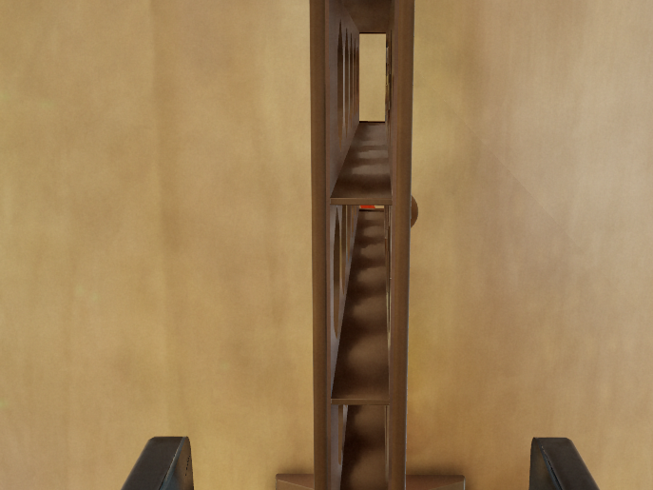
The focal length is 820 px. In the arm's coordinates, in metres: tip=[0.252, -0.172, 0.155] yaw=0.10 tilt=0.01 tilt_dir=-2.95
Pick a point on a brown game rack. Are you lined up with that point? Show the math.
Brown game rack: at (352, 457)
Where the gripper would land: (370, 240)
Offset right in the image ≈ -0.003 m
Offset up in the image ≈ -0.018 m
Image right, in the arm's axes = (cos(yaw), sin(yaw)) = (cos(0.10), sin(0.10)) = (0.995, 0.100)
Image up, in the arm's axes = (-sin(yaw), cos(yaw)) = (-0.100, 0.995)
Move = offset right * image right + offset up * image up = -0.003 * (0.995, 0.100) + (-0.018) * (-0.100, 0.995) = (-0.001, -0.018) m
Goal = tip + move = (0.252, -0.172) + (-0.001, -0.018) = (0.251, -0.190) m
Distance to move = sqrt((-0.001)^2 + (-0.018)^2) = 0.018 m
Lined up (within 0.02 m)? 0.018 < 0.02, so yes
